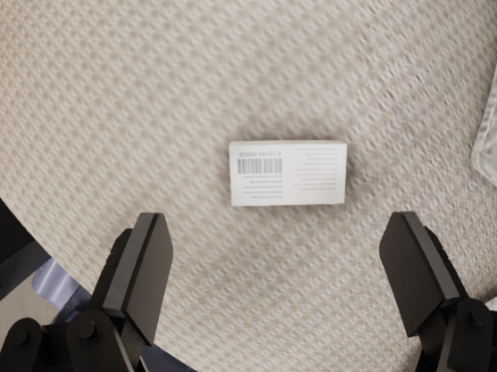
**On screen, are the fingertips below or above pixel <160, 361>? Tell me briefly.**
The fingertips appear above pixel <160, 361> in the frame.

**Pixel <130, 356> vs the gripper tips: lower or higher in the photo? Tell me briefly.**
In the photo, pixel <130, 356> appears lower than the gripper tips.

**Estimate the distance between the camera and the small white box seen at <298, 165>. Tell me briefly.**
That's 13.1cm.

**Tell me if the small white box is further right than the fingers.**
yes

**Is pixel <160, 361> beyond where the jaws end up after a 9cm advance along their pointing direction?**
no

